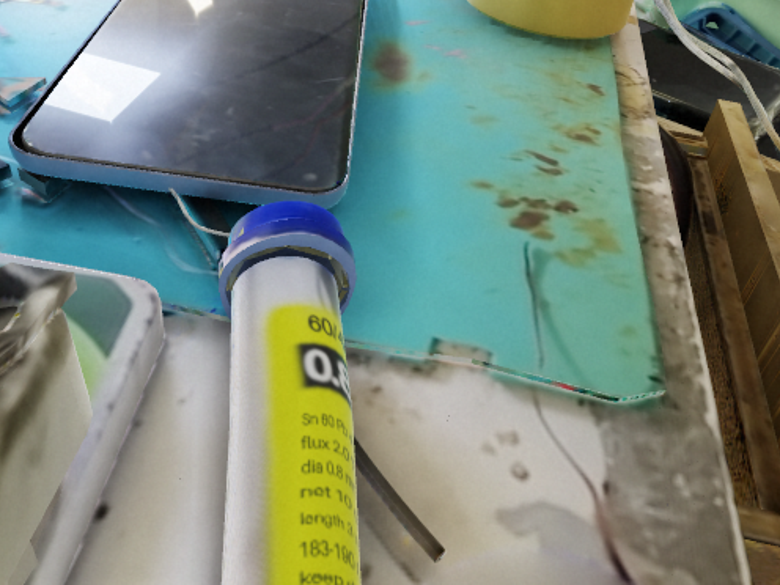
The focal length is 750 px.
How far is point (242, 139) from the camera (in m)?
0.183
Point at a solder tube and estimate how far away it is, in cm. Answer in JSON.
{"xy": [293, 518], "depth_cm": 10.2}
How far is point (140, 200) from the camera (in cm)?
18.1
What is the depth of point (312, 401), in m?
0.115
